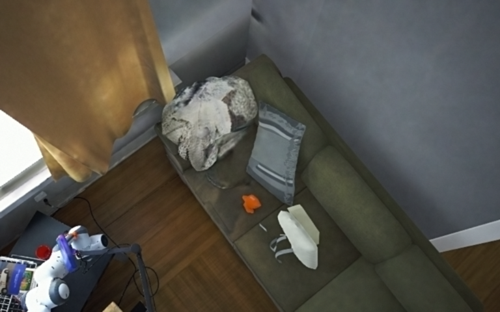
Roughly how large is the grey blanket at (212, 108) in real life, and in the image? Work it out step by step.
Actual span ≈ 55.4 cm
Edges: (178, 147), (239, 78)
Span in the image = √((239 - 178)² + (147 - 78)²) = 92 px
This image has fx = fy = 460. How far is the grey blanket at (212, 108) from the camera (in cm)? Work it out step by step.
Depth = focal length × actual span / span in the image = 460 × 55.4 / 92 = 277.0 cm
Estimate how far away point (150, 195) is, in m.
3.356
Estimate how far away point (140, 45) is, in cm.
215.4
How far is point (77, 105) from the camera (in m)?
2.012
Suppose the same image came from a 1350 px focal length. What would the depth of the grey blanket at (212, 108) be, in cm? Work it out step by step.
Depth = focal length × actual span / span in the image = 1350 × 55.4 / 92 = 812.9 cm
